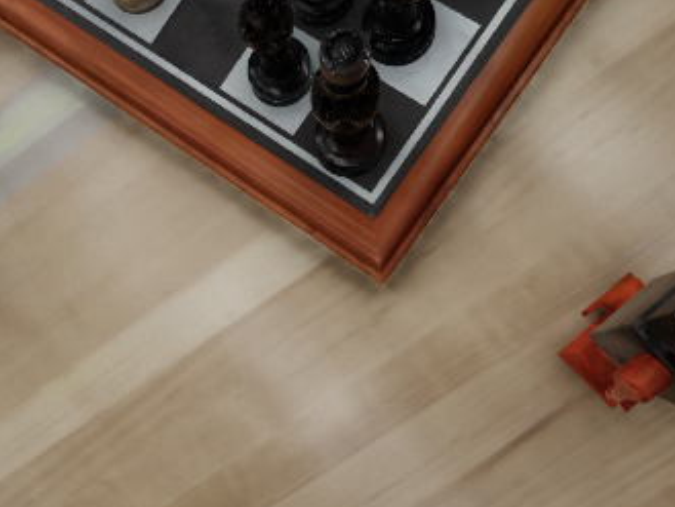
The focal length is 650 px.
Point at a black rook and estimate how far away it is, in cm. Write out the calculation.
Position in the image: (351, 99)
Edges: (312, 104), (379, 99)
Apparent size = √((379 − 312)² + (104 − 99)²) = 67 px
Physical size ≈ 2.3 cm
Distance = focal length × physical size ÷ apparent size = 650 × 2.3 ÷ 67 = 22.3 cm
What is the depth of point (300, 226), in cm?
28.3
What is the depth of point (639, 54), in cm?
27.7
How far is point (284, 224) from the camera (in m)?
0.299
